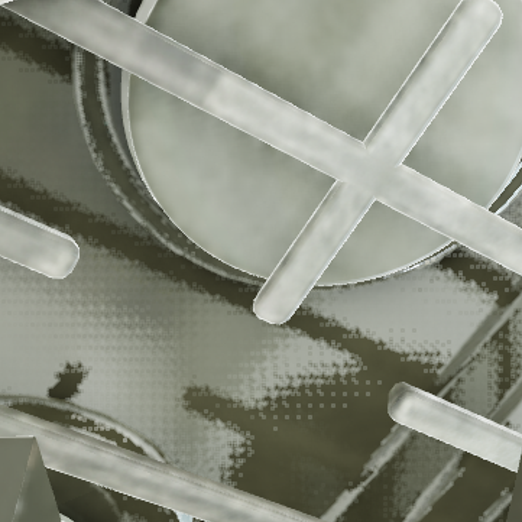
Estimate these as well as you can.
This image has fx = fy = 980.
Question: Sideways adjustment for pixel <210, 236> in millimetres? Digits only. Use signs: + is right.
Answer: -21

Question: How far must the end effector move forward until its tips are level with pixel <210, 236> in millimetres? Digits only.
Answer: 130

